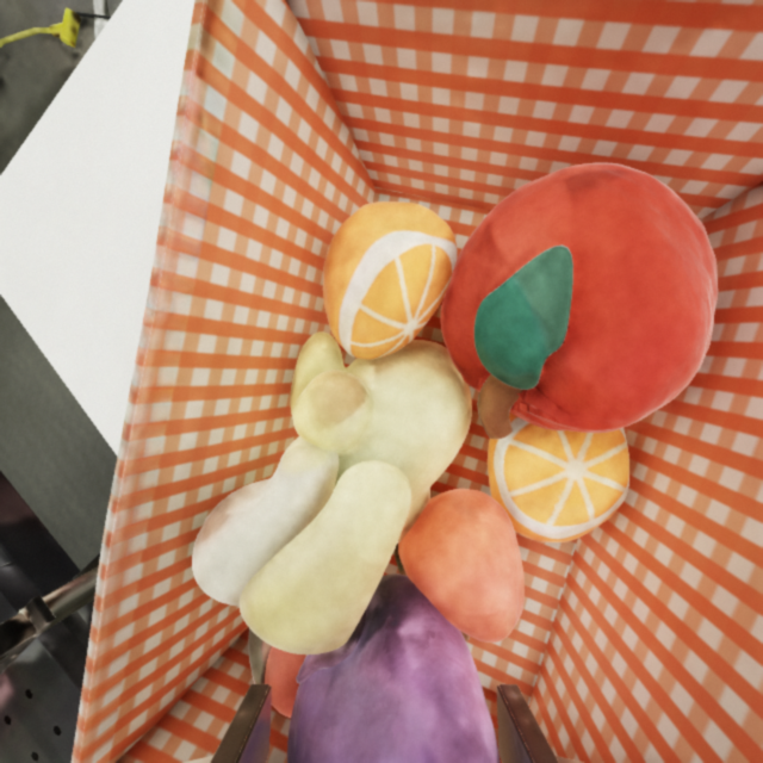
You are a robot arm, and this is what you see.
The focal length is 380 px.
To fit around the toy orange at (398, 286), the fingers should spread 1.8 inches.
